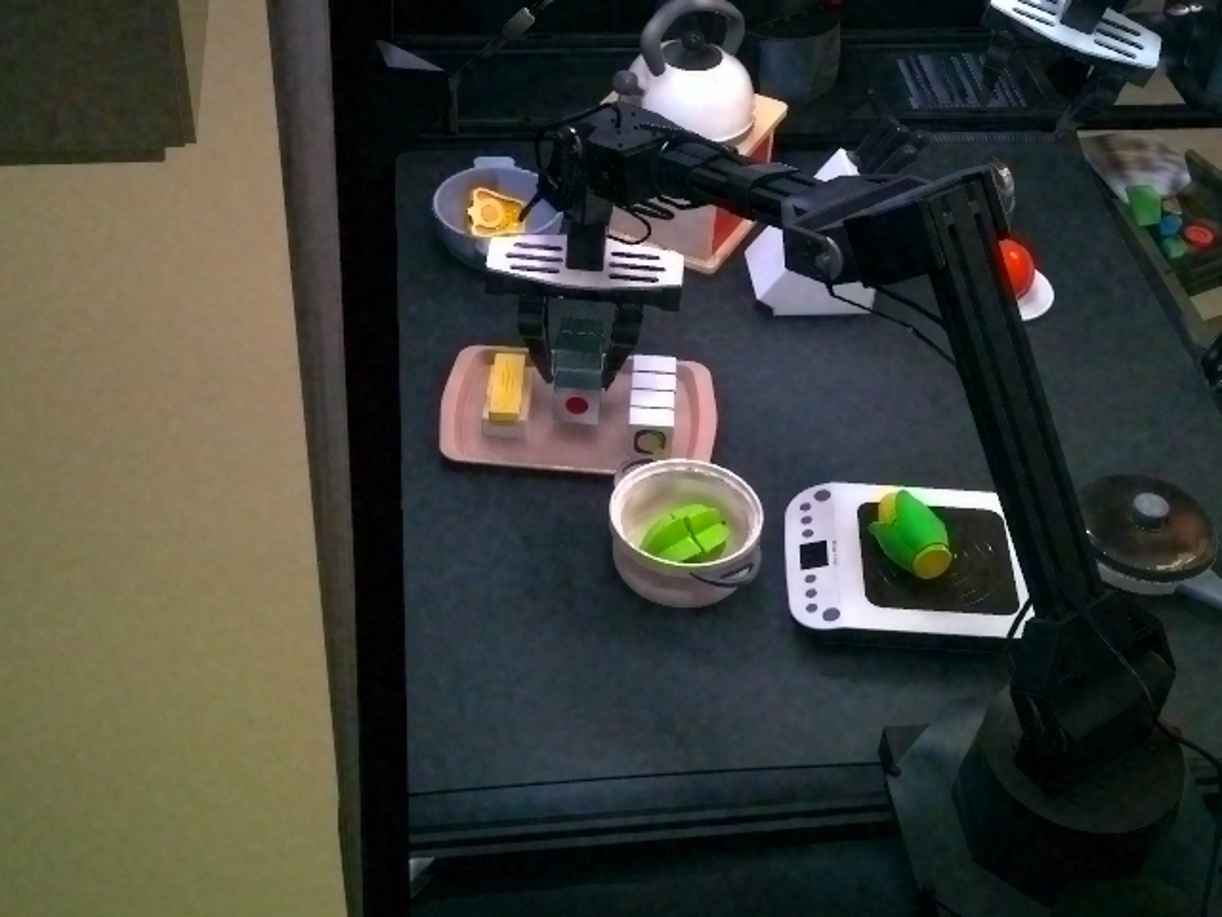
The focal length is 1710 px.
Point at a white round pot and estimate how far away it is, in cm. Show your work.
Position in the image: (652, 484)
Endpoints: (609, 528), (759, 536)
Size in pixels = sqrt((759 - 609)^2 + (536 - 528)^2) = 150 px
Real size ≈ 11.0 cm
Depth = focal length * real size / size in pixels = 1710 * 11.0 / 150 = 125.4 cm
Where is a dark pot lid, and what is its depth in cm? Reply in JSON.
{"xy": [1167, 541], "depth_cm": 129.2}
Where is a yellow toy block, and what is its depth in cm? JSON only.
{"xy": [508, 381], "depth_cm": 140.5}
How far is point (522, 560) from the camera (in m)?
1.301
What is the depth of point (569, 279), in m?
1.293
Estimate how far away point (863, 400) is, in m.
1.463
